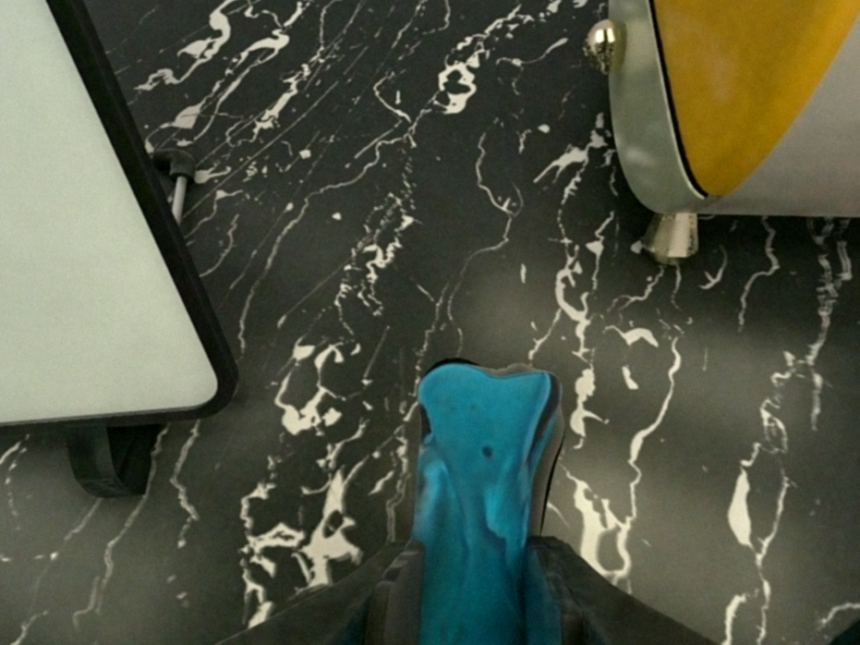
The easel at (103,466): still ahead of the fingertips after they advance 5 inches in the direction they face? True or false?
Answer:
false
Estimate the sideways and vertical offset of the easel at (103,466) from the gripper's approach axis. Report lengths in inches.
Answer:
left: 5.6, down: 1.9
